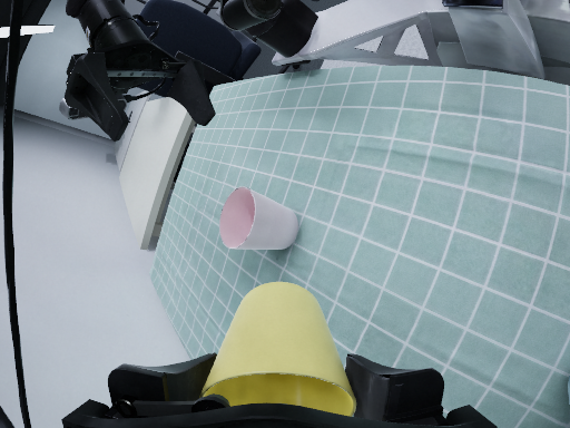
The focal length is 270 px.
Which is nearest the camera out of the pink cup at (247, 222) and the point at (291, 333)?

the point at (291, 333)

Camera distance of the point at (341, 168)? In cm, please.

roughly 33.1 centimeters

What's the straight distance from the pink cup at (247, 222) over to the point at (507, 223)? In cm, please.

roughly 30.9 centimeters

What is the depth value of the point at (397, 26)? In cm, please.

roughly 35.0 centimeters

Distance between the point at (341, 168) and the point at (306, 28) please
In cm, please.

roughly 25.6 centimeters

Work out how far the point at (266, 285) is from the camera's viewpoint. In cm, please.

roughly 16.8 centimeters

